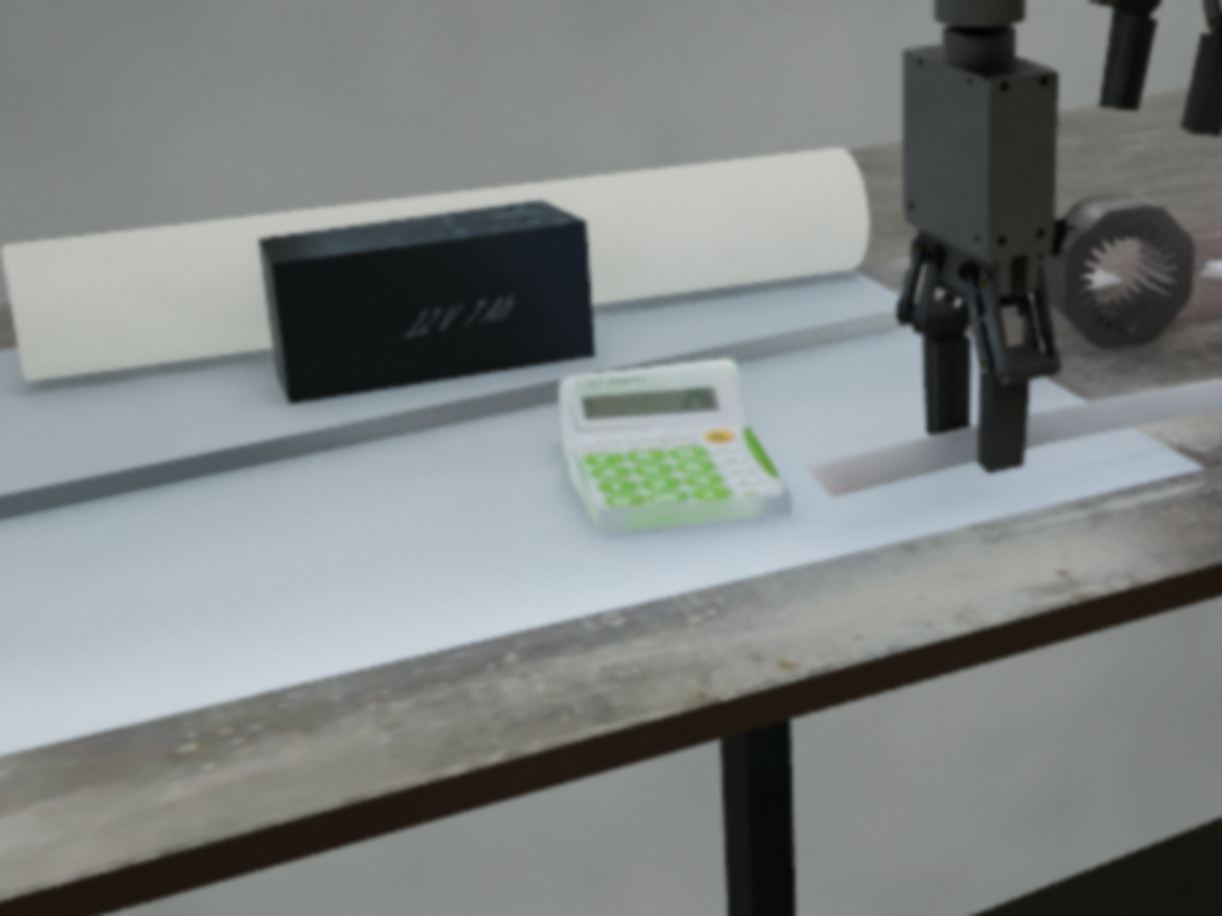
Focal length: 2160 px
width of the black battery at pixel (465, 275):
0.4 ft
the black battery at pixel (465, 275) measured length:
0.7 ft
